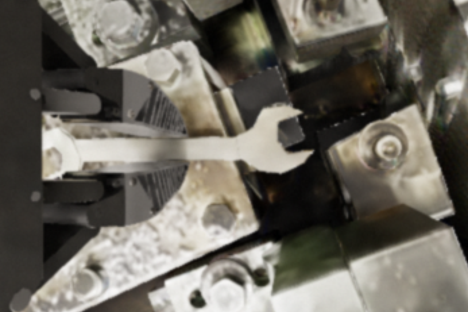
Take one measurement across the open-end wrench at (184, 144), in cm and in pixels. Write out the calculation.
Physical span ≈ 13.3 cm
Opposite edges: (60, 153), (277, 139)
Span in pixels = √((277 − 60)² + (153 − 139)²) = 217 px
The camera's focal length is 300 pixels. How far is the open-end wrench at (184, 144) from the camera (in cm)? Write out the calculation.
Distance = focal length × physical span ÷ span in pixels = 300 × 13.3 ÷ 217 = 18.4 cm
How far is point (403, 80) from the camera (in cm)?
21.2
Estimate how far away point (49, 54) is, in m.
0.101
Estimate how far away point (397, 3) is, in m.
0.196
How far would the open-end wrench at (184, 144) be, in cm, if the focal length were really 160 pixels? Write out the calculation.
Distance = focal length × physical span ÷ span in pixels = 160 × 13.3 ÷ 217 = 9.8 cm
